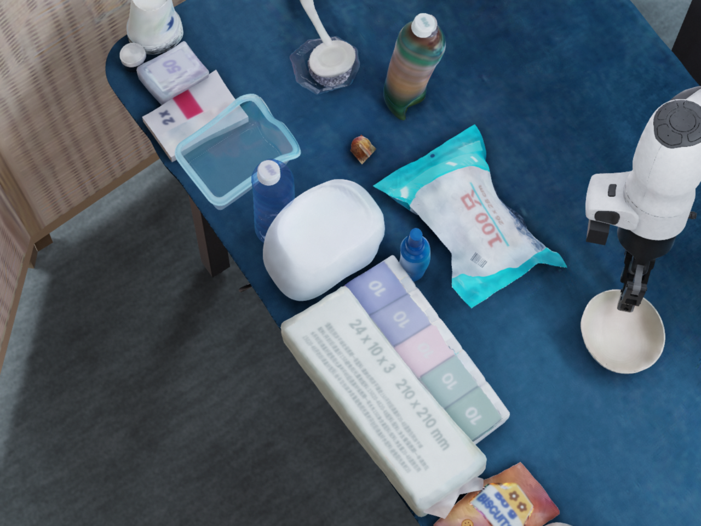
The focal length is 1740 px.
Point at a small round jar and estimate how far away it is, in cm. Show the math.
Location: (133, 54)
Edge pixels: (123, 67), (141, 45)
Size in pixels = √((141 − 123)² + (67 − 45)²) = 28 px
Real size ≈ 4.3 cm
Distance = focal length × real size ÷ size in pixels = 1740 × 4.3 ÷ 28 = 267.2 cm
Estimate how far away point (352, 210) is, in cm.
233.2
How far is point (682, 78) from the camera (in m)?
2.542
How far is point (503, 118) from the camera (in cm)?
251.6
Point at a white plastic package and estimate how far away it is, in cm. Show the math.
Location: (465, 192)
Edge pixels: (424, 156), (508, 284)
Size in pixels = √((508 − 424)² + (284 − 156)²) = 153 px
Real size ≈ 22.1 cm
Distance = focal length × real size ÷ size in pixels = 1740 × 22.1 ÷ 153 = 251.3 cm
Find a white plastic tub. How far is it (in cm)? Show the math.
Location: (306, 266)
Edge pixels: (267, 272), (376, 202)
Size in pixels = √((376 − 267)² + (272 − 202)²) = 130 px
Real size ≈ 17.3 cm
Distance = focal length × real size ÷ size in pixels = 1740 × 17.3 ÷ 130 = 231.6 cm
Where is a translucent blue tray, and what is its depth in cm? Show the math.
Location: (227, 141)
Edge pixels: (195, 183), (277, 120)
Size in pixels = √((277 − 195)² + (183 − 120)²) = 103 px
Real size ≈ 14.8 cm
Distance = focal length × real size ÷ size in pixels = 1740 × 14.8 ÷ 103 = 250.0 cm
